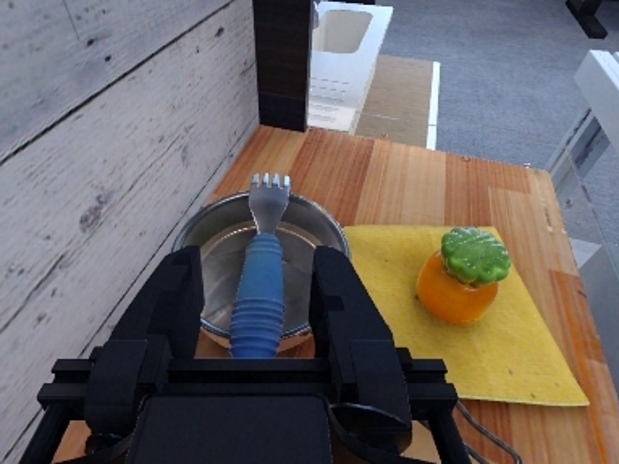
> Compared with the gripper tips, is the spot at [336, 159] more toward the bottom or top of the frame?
Top.
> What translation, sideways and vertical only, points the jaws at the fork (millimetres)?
Left by 2 millimeters, down by 39 millimeters.
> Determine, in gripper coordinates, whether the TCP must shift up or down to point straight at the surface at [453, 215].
Down.
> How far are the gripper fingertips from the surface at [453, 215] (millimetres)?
190 millimeters.
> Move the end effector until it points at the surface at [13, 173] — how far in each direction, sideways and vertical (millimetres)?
Left by 84 millimeters, up by 34 millimeters.
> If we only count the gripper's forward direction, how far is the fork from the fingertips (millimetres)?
12 millimeters.
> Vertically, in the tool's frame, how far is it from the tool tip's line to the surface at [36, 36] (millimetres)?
Up by 75 millimeters.
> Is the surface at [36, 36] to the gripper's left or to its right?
Left.
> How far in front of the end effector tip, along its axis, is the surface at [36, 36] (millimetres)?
37 millimeters.
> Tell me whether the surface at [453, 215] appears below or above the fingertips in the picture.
Above.
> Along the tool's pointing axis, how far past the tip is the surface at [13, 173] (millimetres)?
16 millimeters.
